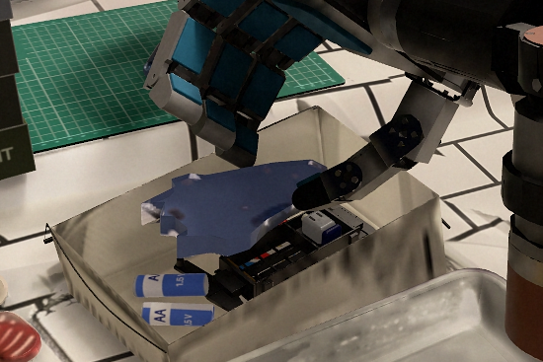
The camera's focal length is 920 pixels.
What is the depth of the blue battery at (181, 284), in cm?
60.5
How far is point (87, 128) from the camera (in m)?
0.718
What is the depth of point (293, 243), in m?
0.658
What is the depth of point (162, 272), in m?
0.634
